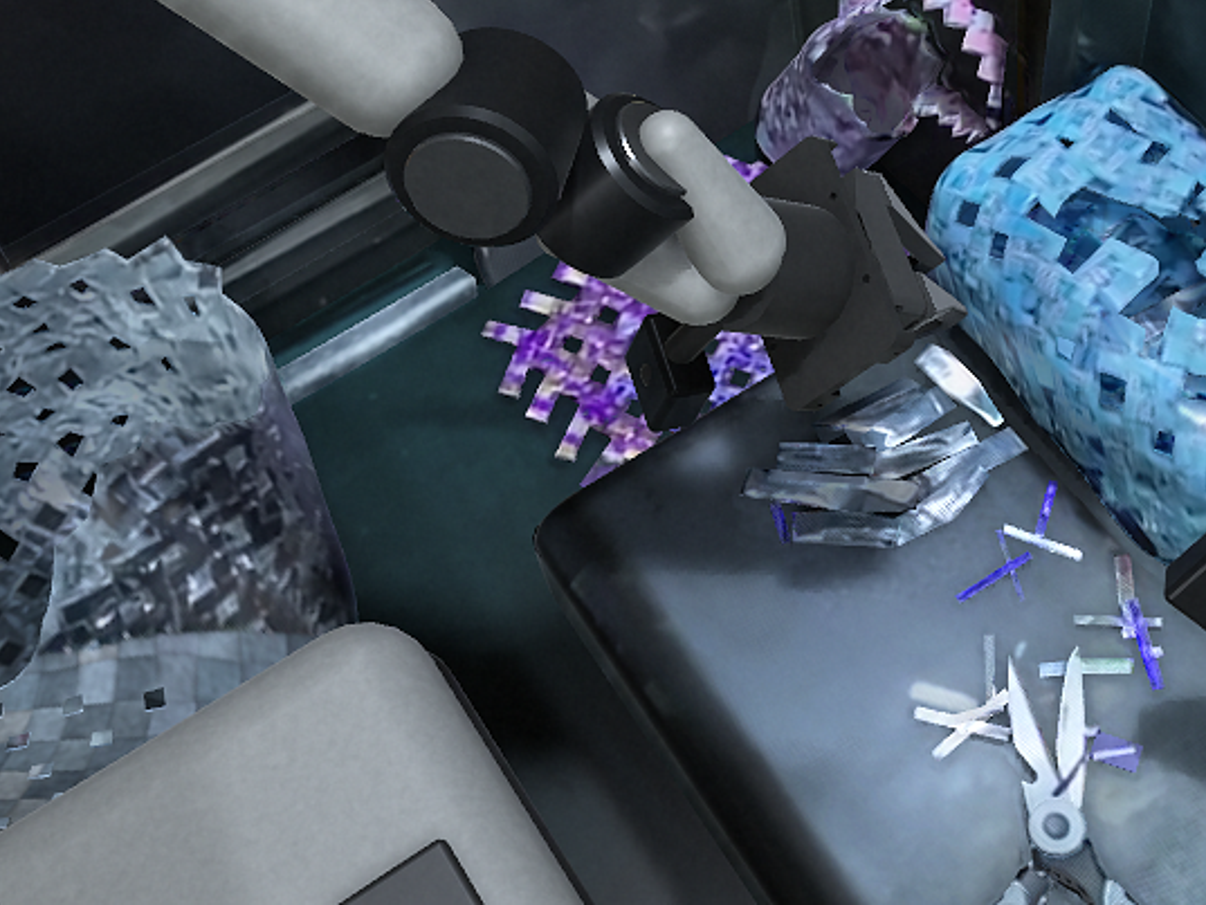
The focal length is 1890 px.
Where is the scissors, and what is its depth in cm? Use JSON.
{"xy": [1072, 858], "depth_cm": 83.9}
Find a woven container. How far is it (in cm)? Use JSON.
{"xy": [845, 90], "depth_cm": 128.9}
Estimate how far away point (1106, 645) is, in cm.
90.4
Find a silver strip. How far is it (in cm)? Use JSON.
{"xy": [888, 495], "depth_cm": 94.5}
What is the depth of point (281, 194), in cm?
117.4
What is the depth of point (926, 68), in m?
1.16
